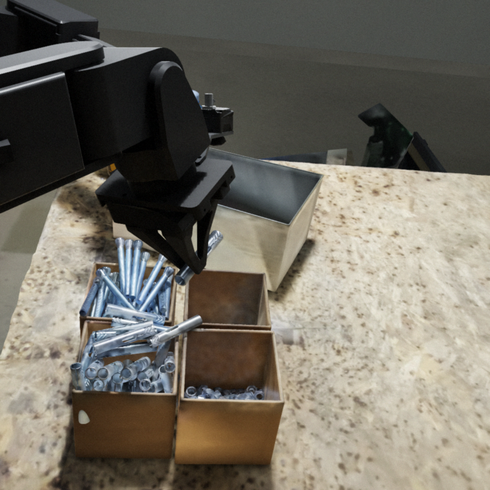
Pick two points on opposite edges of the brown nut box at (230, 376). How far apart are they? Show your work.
True size ~ 15.5 cm
Opposite edges: (228, 464), (232, 329)
Size in the image = sqrt((232 - 228)**2 + (464 - 329)**2) = 135 px
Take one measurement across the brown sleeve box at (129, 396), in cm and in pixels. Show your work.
True size ~ 10.9 cm
Opposite edges: (71, 395), (176, 397)
Size in the image = sqrt((176 - 71)**2 + (397 - 395)**2) = 105 px
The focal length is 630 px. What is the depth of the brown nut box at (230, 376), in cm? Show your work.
Depth = focal length * true size / size in the image = 630 * 15.5 / 135 = 72.3 cm
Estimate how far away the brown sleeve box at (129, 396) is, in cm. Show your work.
Depth = focal length * true size / size in the image = 630 * 10.9 / 105 = 65.4 cm
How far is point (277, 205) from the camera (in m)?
1.129
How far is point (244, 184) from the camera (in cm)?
112.9
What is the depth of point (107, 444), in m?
0.716
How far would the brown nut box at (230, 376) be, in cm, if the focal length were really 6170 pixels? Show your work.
Depth = focal length * true size / size in the image = 6170 * 15.5 / 135 = 708.4 cm
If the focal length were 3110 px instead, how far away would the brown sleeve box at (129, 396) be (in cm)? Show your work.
Depth = focal length * true size / size in the image = 3110 * 10.9 / 105 = 322.8 cm
